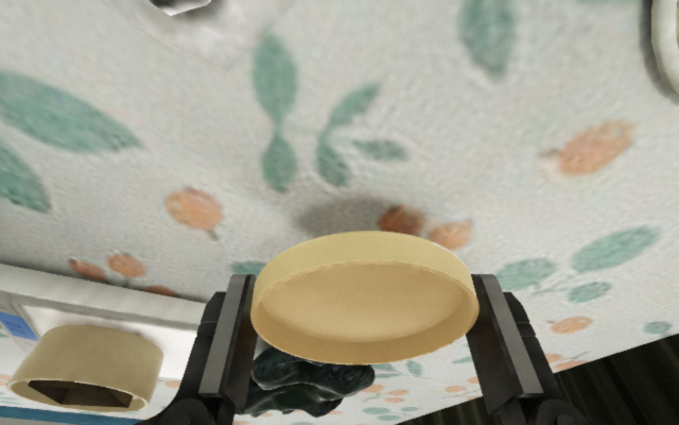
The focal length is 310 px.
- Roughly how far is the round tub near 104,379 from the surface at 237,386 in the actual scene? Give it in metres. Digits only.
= 0.119
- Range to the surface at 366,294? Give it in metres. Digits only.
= 0.108
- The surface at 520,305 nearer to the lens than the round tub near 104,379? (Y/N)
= Y
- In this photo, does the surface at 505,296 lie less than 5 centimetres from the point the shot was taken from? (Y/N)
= N
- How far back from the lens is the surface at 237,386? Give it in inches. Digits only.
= 3.5
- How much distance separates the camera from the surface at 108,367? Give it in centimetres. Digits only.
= 16.2
